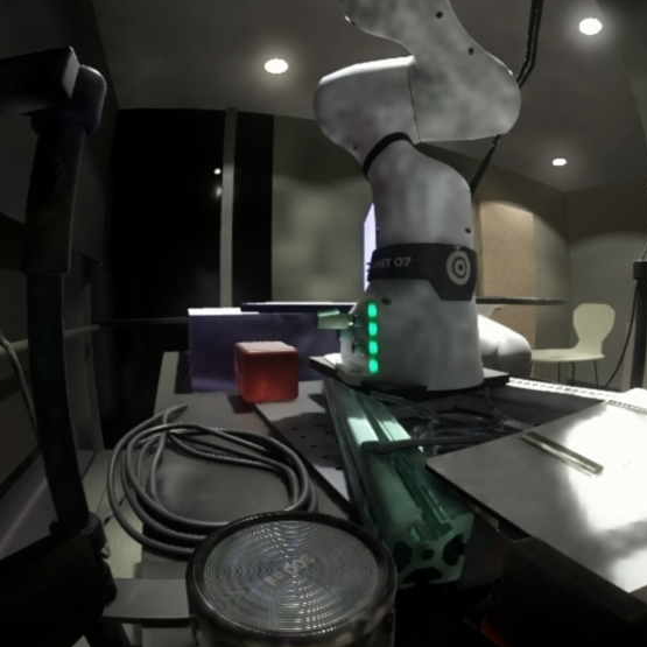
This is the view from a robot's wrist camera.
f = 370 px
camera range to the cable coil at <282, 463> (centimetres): 27.8
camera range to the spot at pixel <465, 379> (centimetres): 33.7
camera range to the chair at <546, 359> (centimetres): 166.4
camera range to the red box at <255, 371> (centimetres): 44.9
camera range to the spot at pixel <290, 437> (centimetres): 33.4
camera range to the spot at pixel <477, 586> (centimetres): 13.9
